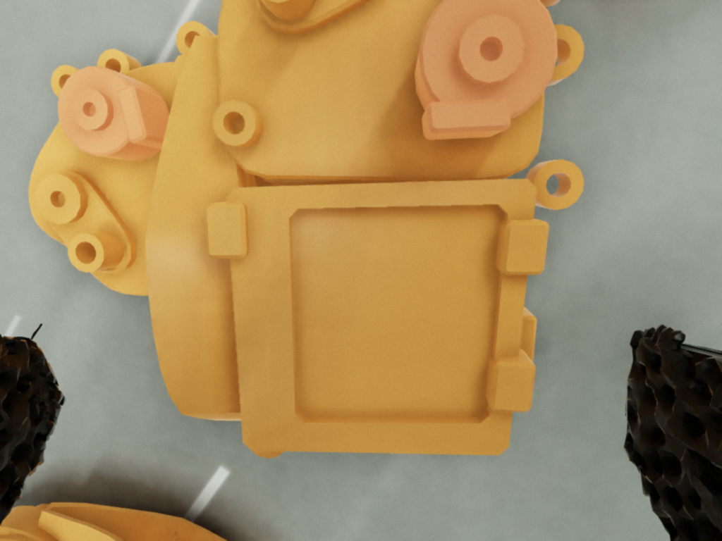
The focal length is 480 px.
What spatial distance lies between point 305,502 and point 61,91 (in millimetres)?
126

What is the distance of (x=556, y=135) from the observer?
4.73 inches

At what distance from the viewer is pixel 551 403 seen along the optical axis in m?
0.130

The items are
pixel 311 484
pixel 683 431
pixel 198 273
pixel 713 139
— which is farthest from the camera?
pixel 311 484

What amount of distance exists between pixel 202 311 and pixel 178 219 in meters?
0.017

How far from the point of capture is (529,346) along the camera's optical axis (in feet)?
0.288

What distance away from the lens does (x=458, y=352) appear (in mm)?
79

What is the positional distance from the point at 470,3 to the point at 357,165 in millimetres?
29

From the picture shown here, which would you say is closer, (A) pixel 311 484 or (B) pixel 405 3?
(B) pixel 405 3

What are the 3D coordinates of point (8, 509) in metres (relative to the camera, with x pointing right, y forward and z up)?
(-0.049, 0.067, -0.034)

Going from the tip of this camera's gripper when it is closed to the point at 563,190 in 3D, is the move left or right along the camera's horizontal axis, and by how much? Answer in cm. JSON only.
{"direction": "right", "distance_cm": 4.0}

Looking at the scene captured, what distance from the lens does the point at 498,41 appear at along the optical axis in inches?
2.46

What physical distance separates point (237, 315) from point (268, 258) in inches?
0.45

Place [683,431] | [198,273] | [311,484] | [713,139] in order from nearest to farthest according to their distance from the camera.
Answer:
1. [683,431]
2. [198,273]
3. [713,139]
4. [311,484]

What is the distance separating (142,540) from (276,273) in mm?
114

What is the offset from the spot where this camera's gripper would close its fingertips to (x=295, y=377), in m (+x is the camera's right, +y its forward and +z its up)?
(-0.007, 0.005, -0.002)

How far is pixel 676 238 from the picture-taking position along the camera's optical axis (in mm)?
120

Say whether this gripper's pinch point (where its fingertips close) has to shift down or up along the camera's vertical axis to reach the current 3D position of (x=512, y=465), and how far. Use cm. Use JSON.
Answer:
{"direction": "down", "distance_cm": 3.8}

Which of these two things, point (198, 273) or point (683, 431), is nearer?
point (683, 431)

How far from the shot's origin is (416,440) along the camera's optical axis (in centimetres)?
8.1

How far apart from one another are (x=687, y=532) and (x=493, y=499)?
8.1 cm

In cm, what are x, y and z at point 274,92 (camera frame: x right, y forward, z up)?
(-1.4, 8.0, 3.0)

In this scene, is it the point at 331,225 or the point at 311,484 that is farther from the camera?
the point at 311,484

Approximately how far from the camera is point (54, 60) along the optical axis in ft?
0.441

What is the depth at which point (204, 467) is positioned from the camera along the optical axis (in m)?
0.147

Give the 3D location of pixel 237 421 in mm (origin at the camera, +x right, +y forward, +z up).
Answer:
(-37, 143, -45)

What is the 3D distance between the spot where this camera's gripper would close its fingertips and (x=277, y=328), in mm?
12
